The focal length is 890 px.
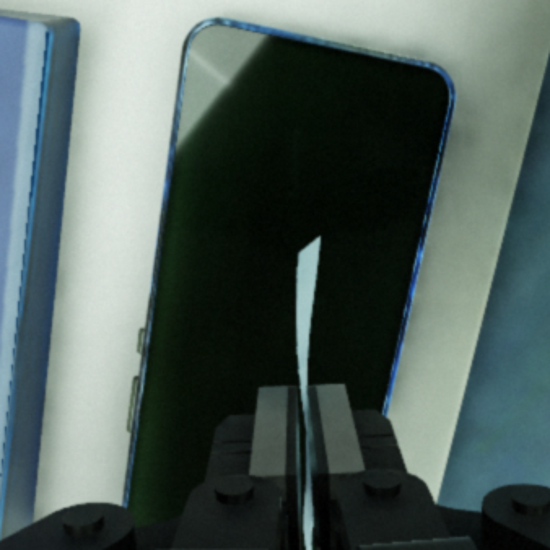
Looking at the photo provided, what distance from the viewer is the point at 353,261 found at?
255mm

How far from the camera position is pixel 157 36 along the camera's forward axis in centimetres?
25.0

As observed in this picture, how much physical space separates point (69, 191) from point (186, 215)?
0.035m

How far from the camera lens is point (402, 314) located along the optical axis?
25.8cm

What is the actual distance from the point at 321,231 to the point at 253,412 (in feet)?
0.192

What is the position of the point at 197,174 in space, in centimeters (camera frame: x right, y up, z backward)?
(-2.1, 2.7, -25.0)

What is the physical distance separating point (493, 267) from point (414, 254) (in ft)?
0.096

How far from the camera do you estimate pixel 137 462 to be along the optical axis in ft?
0.888

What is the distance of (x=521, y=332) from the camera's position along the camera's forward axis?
0.280 m

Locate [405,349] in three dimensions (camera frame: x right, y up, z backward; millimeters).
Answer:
(40, -23, -271)

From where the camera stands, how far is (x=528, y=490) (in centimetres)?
10.8

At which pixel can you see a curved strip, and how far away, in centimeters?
[309,267], 14.7 centimeters

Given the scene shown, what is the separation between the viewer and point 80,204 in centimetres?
26.1

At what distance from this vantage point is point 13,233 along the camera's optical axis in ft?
0.744

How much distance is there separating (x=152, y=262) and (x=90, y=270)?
18 mm
